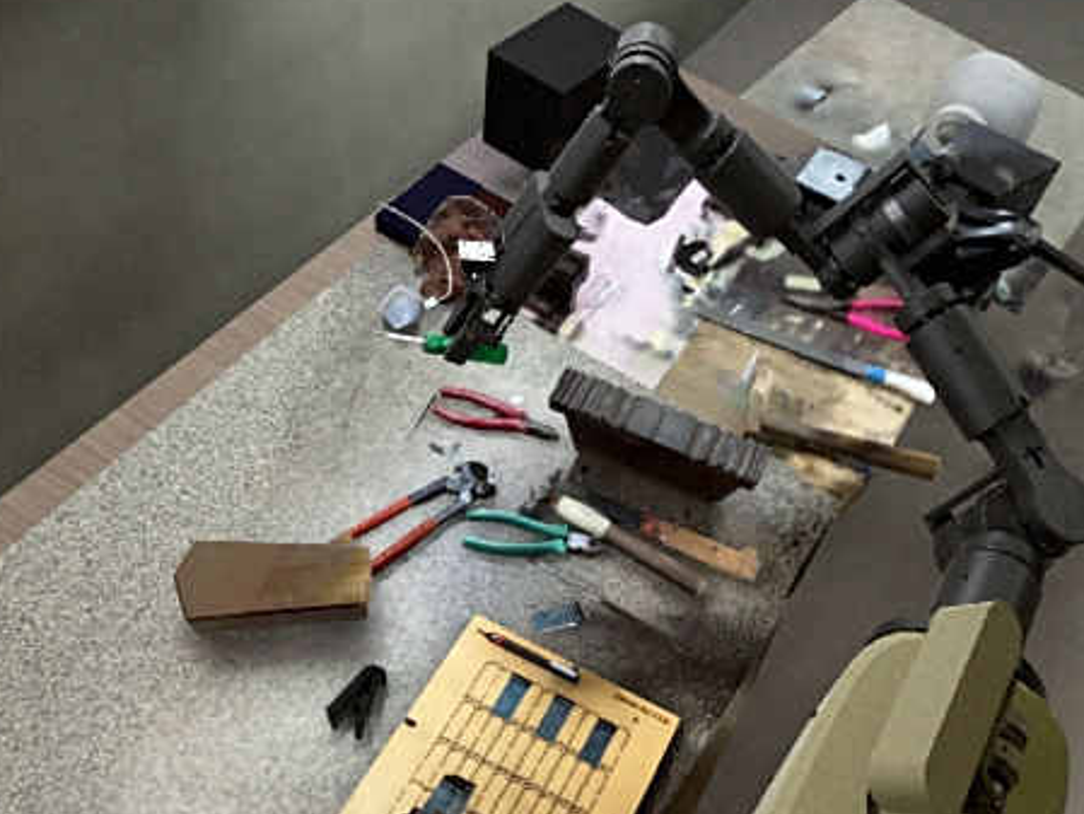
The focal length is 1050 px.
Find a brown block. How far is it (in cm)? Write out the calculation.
Pixel: (276, 580)
Opposite edges: (176, 586), (371, 586)
Size in pixels = 371 - 176 = 195 px
True size ≈ 18.8 cm
Depth = focal length · true size / size in pixels = 1050 · 18.8 / 195 = 101.2 cm
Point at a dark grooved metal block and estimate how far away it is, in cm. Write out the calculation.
Pixel: (672, 448)
Opposite edges: (628, 504), (668, 405)
Size in pixels = √((668 - 628)² + (504 - 405)²) = 107 px
True size ≈ 13.4 cm
Depth = focal length · true size / size in pixels = 1050 · 13.4 / 107 = 131.5 cm
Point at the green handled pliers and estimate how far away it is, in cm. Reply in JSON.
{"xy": [587, 549], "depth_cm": 123.8}
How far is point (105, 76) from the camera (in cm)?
151.9
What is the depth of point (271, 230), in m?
2.051
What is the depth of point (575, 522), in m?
1.254
